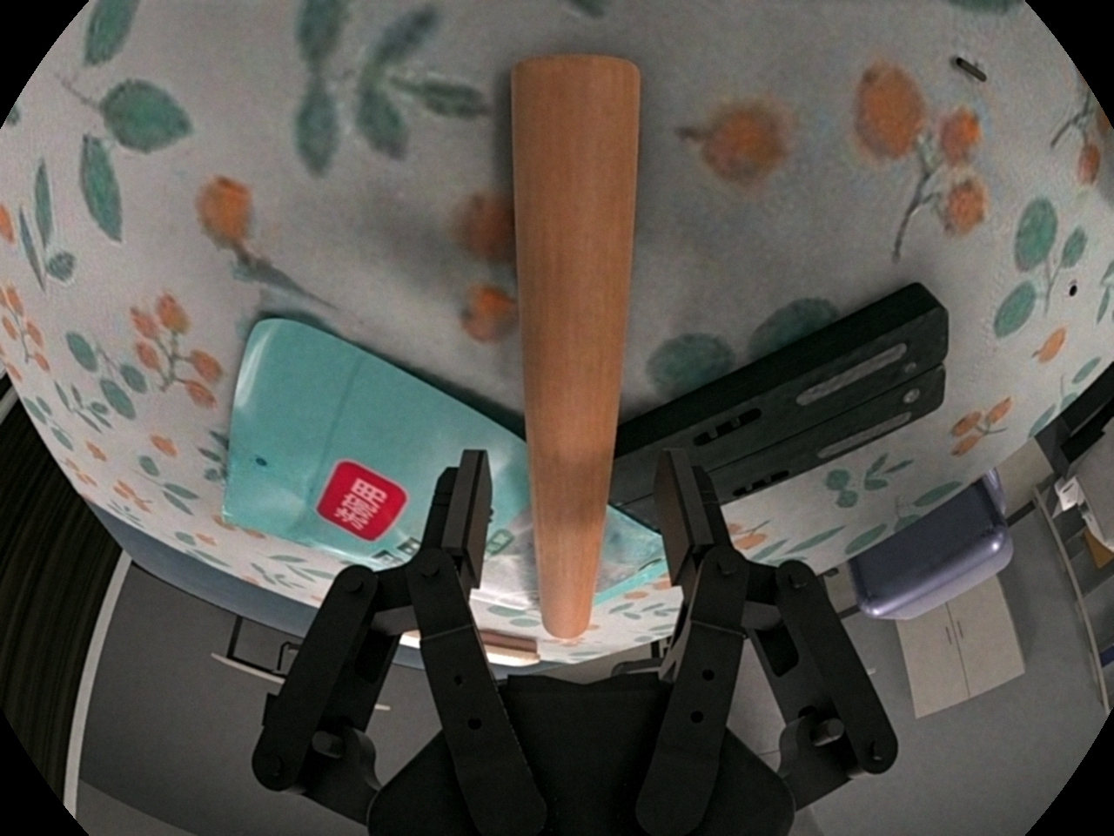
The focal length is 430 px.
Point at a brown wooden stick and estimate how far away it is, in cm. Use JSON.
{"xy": [577, 153], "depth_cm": 6.9}
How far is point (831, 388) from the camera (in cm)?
12.7
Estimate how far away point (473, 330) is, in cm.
13.4
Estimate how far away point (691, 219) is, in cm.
10.5
